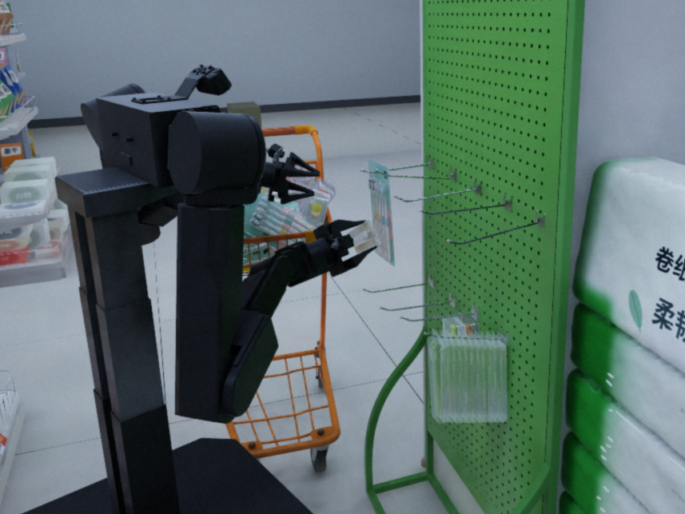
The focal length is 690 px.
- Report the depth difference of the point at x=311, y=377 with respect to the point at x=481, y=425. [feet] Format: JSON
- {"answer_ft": 3.2}
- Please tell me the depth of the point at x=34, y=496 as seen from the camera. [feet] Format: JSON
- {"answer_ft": 6.6}
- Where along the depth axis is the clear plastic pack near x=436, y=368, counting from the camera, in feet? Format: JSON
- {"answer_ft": 4.3}
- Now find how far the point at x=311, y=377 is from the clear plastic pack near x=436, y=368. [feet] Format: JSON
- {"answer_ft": 4.1}
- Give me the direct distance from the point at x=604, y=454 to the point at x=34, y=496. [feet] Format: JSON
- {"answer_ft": 5.1}
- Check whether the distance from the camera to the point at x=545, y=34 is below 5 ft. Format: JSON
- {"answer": true}
